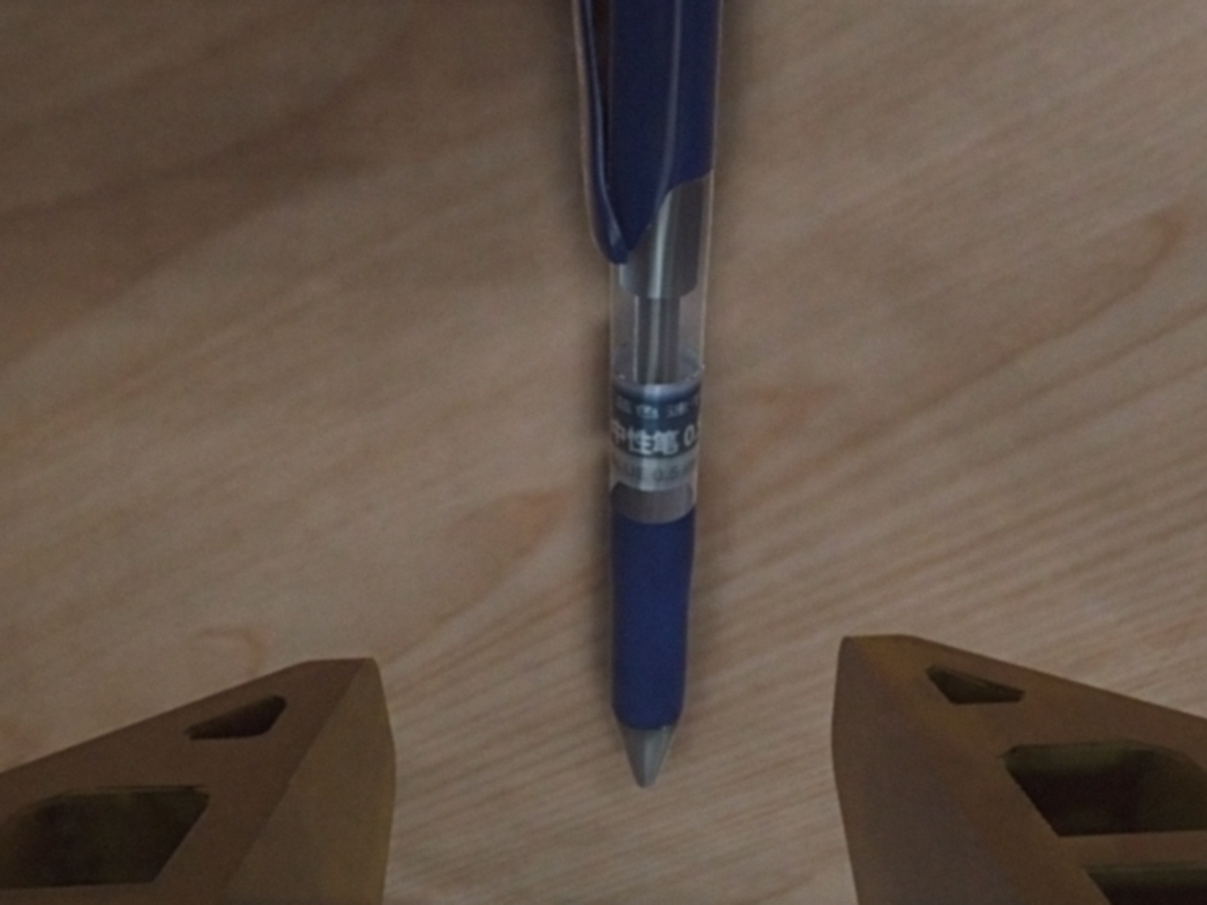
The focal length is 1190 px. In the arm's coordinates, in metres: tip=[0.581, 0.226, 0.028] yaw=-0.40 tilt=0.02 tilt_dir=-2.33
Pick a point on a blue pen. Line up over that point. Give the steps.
Blue pen: pixel (647, 481)
Spot straight below the gripper: (606, 329)
Gap right in the picture ≈ 0.004 m
Gap up in the picture ≈ -0.015 m
Picture right, in the arm's axes = (cos(yaw), sin(yaw)) = (cos(-0.40), sin(-0.40)) = (0.921, -0.389)
Picture up, in the arm's axes = (-sin(yaw), cos(yaw)) = (0.389, 0.921)
Move = gap right × picture right + gap up × picture up = 0.004 × (0.921, -0.389) + (-0.015) × (0.389, 0.921) = (-0.002, -0.015) m
Target = tip + move = (0.581, 0.226) + (-0.002, -0.015) = (0.579, 0.211) m
Length of the move = √((-0.002)² + (-0.015)²) = 0.015 m
Lined up before the move (within 0.02 m)? 0.015 < 0.02, so yes
